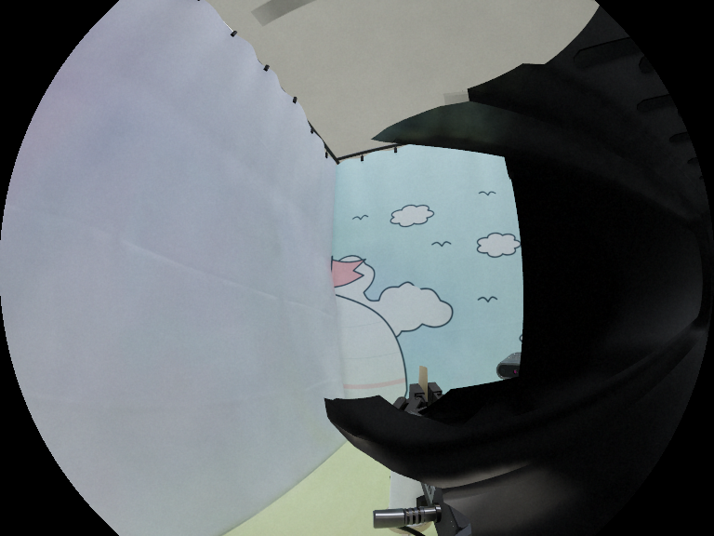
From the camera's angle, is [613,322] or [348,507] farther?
[348,507]

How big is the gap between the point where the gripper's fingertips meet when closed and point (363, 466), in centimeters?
43.2

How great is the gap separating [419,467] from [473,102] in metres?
0.025

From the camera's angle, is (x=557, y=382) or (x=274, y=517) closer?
(x=557, y=382)

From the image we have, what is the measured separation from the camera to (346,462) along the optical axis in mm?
458

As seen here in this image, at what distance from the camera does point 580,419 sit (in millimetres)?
13

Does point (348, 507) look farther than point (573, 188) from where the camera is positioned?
Yes

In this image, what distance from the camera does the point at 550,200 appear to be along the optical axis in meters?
0.014

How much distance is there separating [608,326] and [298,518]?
47.2cm

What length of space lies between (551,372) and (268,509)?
492mm

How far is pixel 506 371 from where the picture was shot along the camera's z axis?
26.6 centimetres

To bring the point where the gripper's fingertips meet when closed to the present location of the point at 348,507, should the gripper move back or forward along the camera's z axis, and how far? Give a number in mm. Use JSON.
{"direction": "forward", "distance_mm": 98}

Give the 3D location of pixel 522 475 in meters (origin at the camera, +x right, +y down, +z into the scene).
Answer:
(0.011, 0.014, 0.010)

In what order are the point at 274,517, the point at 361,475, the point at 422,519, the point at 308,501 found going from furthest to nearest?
1. the point at 361,475
2. the point at 308,501
3. the point at 274,517
4. the point at 422,519

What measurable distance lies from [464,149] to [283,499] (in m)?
0.525

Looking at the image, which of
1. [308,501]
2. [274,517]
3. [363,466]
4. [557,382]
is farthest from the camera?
[363,466]

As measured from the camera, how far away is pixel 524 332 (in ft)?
0.048

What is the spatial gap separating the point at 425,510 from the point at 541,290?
10.0 centimetres

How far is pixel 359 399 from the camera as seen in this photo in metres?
0.016

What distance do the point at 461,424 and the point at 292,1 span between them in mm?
1738

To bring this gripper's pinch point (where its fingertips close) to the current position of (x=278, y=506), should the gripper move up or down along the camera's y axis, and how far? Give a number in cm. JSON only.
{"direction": "down", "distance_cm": 30.5}

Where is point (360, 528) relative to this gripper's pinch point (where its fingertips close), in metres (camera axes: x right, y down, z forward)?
(-0.049, 0.294, 0.042)

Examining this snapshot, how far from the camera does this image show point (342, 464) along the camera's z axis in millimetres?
444

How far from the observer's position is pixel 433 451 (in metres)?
0.014

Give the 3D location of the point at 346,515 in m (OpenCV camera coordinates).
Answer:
(-0.018, 0.407, 0.260)

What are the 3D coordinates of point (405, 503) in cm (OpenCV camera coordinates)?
(4.4, 21.5, 14.8)

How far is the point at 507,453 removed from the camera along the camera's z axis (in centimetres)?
1.2
